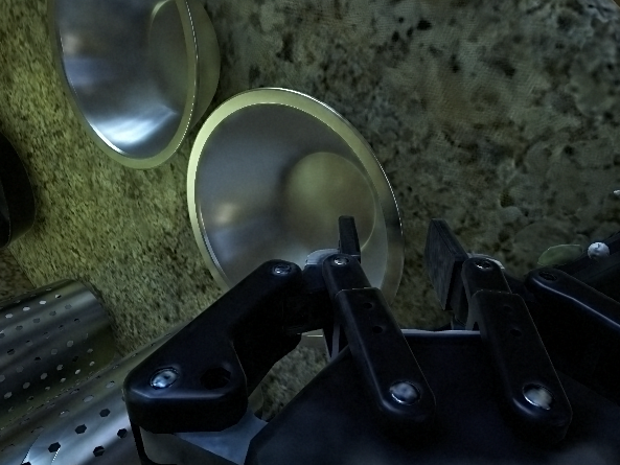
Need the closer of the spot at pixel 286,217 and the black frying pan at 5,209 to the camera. the spot at pixel 286,217
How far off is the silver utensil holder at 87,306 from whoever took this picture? 46.2 centimeters
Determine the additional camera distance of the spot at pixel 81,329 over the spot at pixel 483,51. 27.8 centimeters
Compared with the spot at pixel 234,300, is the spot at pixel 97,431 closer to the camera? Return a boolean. false
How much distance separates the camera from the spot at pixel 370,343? 8.5 centimeters
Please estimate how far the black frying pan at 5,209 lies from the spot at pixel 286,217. 45.6 centimeters
